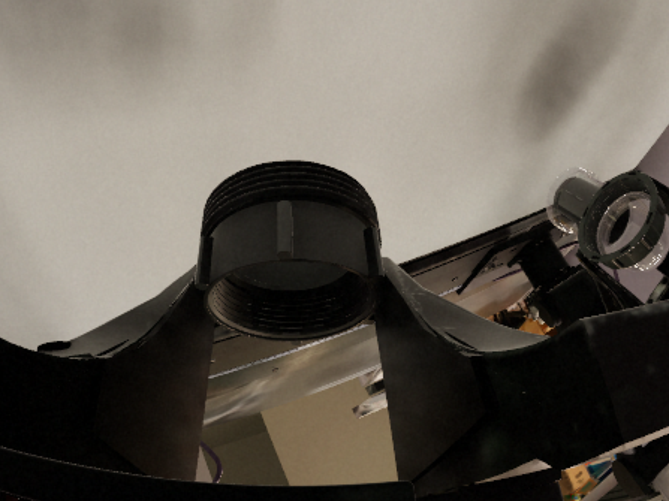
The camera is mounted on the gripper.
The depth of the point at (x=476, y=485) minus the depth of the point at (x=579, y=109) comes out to -29 cm.
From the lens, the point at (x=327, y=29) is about 18 cm away.
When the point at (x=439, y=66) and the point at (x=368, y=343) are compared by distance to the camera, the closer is the point at (x=439, y=66).
